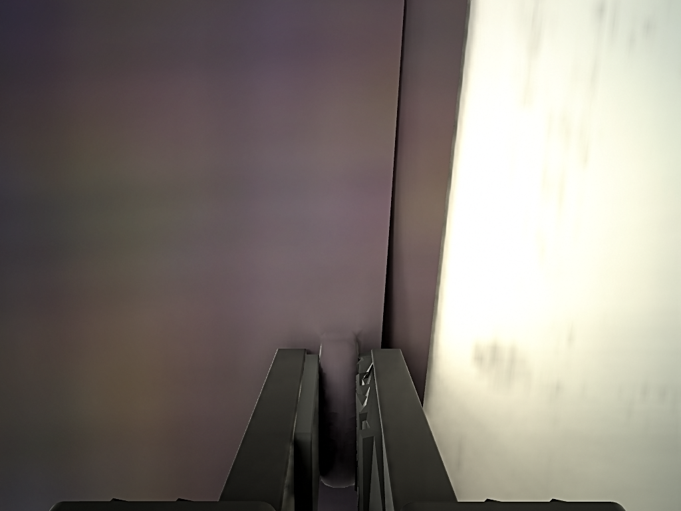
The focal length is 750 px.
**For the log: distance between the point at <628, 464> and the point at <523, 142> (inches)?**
About 3.4 inches.

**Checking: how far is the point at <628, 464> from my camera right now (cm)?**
About 19.2 centimetres.

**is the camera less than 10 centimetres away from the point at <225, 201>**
No.

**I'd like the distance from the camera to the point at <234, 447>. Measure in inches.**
About 7.2 inches.

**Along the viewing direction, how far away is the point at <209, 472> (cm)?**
About 18.4 centimetres.

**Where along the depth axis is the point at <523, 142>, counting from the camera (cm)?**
About 17.9 centimetres.

